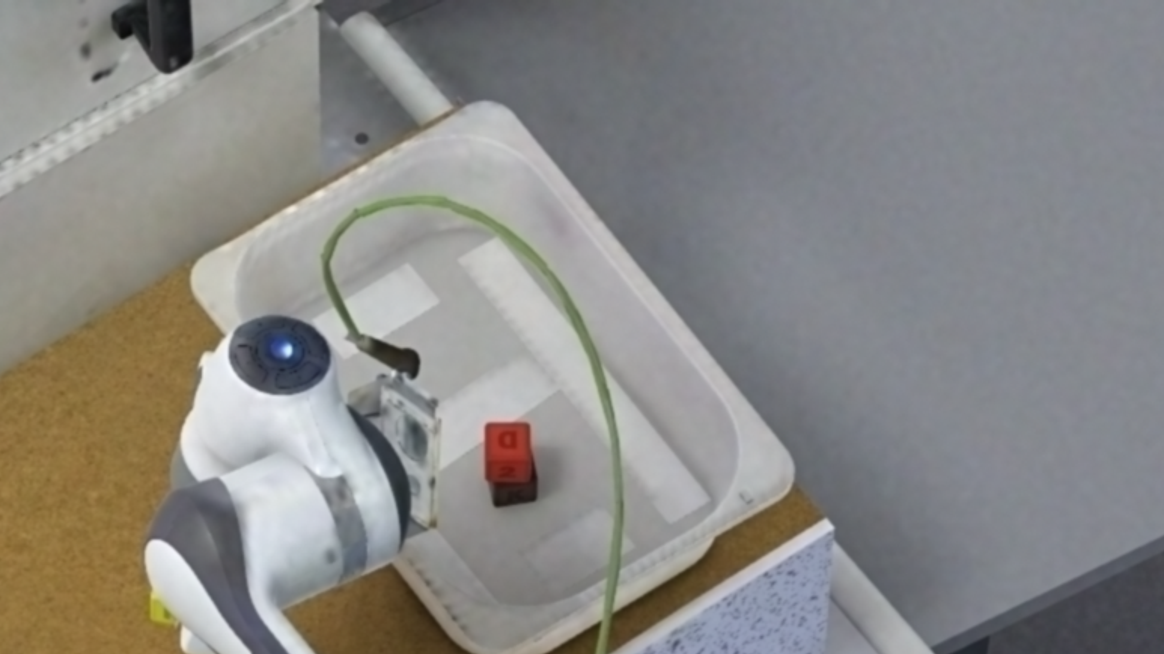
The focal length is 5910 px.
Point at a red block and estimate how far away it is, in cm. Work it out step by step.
Pixel: (509, 455)
Edge pixels: (508, 421), (508, 481)
Size in the image = 481 - 421 = 60 px
Physical size ≈ 4.5 cm
Depth = focal length * physical size / size in the image = 5910 * 4.5 / 60 = 443.2 cm
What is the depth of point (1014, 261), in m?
4.823
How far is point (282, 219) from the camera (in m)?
4.477
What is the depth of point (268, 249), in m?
4.486
